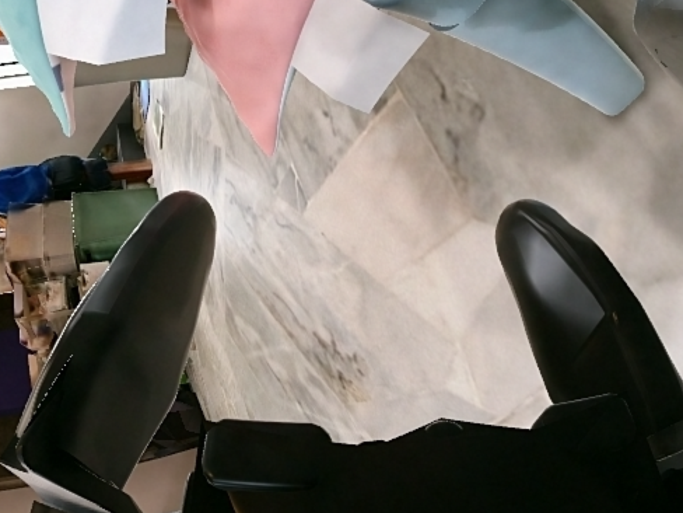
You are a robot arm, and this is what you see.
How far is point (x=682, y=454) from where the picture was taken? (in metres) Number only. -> 0.031
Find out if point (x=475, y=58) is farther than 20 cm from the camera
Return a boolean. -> true
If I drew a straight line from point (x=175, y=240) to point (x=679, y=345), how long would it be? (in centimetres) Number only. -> 40.8
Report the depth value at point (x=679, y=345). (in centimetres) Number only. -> 27.3
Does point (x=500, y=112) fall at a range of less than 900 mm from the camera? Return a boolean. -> true
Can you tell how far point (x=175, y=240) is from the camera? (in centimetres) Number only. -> 7.9
